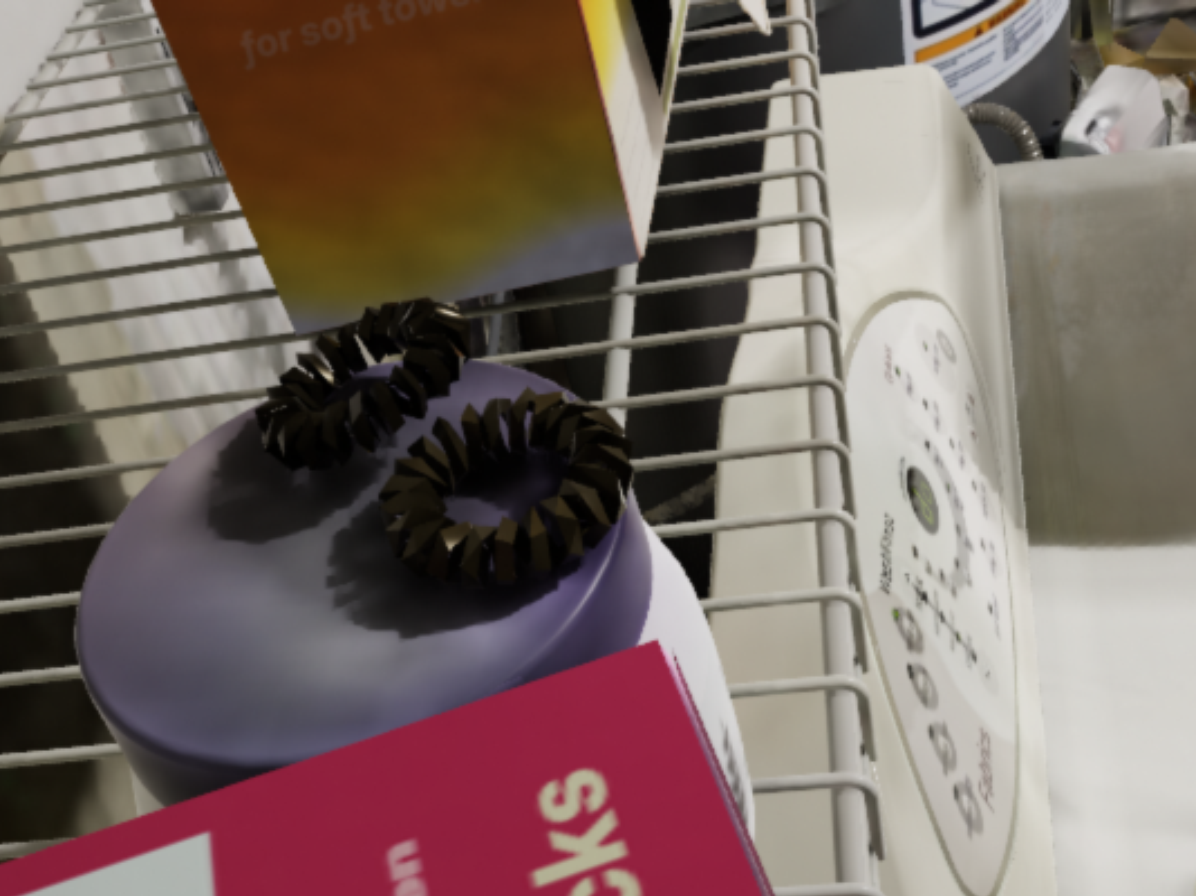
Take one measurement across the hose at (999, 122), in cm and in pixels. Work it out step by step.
Physical span ≈ 5.9 cm
Edge pixels: (972, 104), (1041, 150)
Span in pixels = sqrt((1041 - 972)^2 + (150 - 104)^2) = 83 px
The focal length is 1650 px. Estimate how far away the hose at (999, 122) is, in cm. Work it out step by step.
Distance from the camera = focal length * physical span / span in pixels = 1650 * 5.9 / 83 = 117.3 cm
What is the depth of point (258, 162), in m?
0.420
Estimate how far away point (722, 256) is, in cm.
126.0
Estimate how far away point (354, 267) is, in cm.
44.1
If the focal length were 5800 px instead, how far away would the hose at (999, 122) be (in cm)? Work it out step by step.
Distance from the camera = focal length * physical span / span in pixels = 5800 * 5.9 / 83 = 412.3 cm
